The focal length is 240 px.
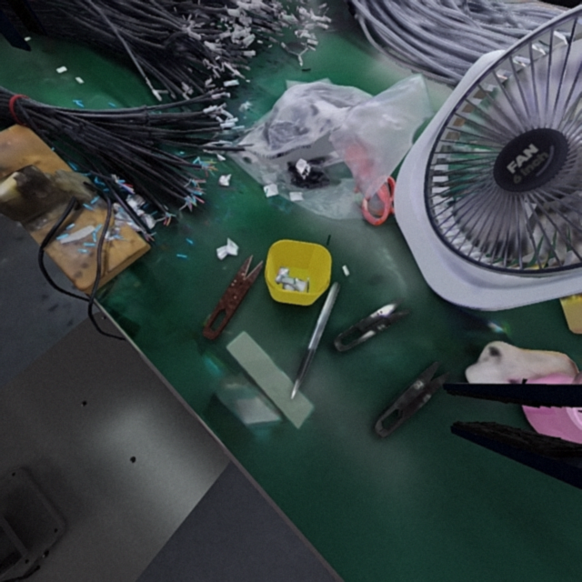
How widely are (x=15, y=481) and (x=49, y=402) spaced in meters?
0.149

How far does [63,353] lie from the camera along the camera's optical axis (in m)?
0.589

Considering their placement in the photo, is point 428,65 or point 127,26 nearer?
point 127,26

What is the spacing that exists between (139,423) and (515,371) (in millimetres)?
699

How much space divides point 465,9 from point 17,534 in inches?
51.27

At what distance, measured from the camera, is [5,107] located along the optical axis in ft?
0.970

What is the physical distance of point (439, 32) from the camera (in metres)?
0.410

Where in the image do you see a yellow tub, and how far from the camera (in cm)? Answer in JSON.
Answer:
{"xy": [313, 257], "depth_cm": 24.9}

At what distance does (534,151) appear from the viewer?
6.62 inches

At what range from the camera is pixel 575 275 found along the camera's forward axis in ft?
0.553

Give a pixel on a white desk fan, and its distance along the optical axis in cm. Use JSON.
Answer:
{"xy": [539, 152], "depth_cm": 16.6}

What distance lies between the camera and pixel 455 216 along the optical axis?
0.249m

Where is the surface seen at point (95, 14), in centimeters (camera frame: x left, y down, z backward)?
(26.6, -37.6, -32.1)

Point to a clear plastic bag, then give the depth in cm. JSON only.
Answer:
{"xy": [313, 119], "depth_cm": 30.1}

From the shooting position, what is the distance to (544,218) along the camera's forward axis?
0.207 metres

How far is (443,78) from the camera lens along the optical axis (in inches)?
15.92

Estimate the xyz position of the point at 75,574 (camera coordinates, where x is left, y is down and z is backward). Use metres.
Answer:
(0.425, 0.557, -0.466)

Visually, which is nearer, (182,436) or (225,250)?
(225,250)

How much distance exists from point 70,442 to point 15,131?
1.996ft

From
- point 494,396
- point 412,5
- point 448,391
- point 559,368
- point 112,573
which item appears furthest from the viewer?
point 112,573

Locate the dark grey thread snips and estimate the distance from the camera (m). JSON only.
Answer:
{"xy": [404, 405], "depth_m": 0.232}
